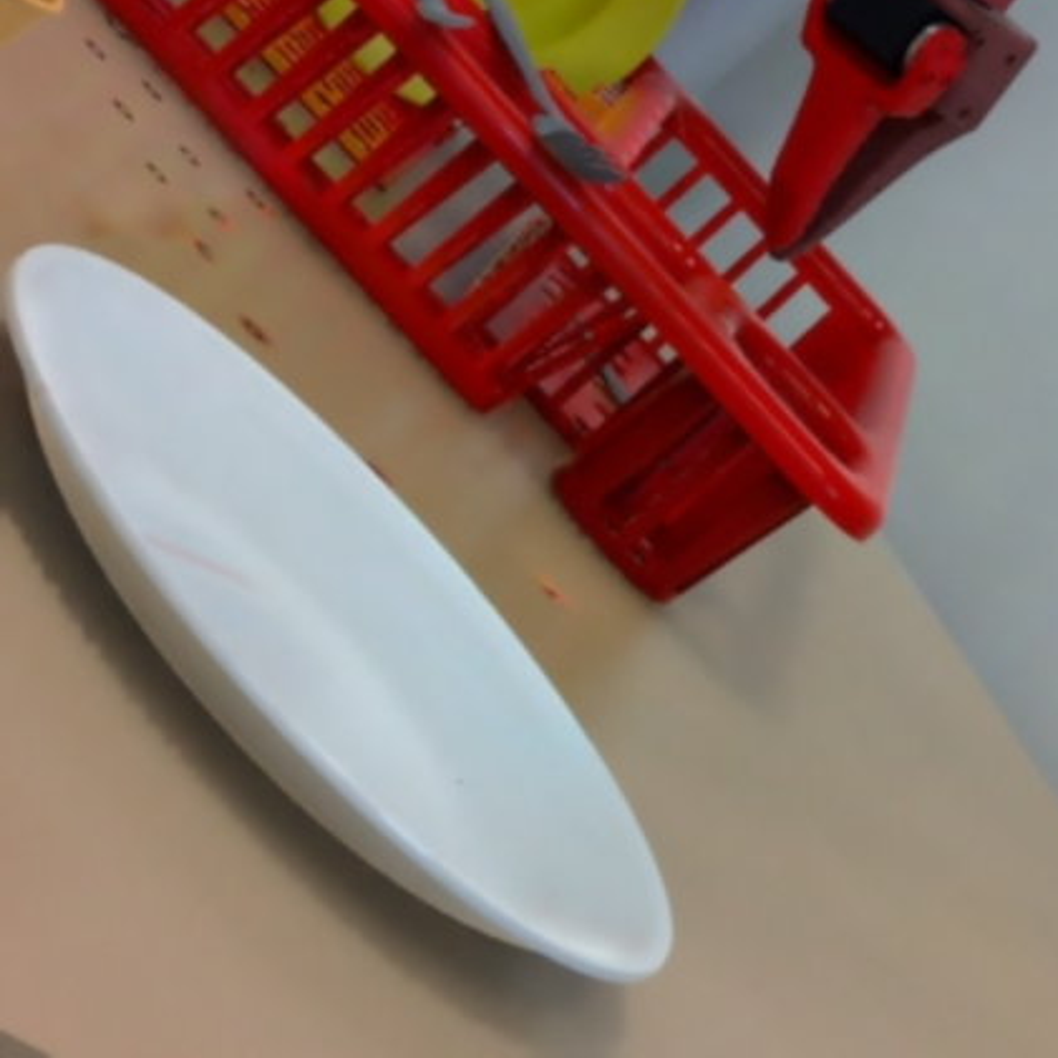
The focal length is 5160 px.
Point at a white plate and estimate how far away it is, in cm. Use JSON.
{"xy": [311, 588], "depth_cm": 112.5}
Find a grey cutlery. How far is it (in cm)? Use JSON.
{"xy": [555, 132], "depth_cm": 134.3}
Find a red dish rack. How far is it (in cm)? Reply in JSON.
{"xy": [744, 442], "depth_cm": 138.5}
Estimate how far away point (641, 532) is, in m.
1.40
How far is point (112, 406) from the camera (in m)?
1.09
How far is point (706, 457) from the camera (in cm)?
138.8
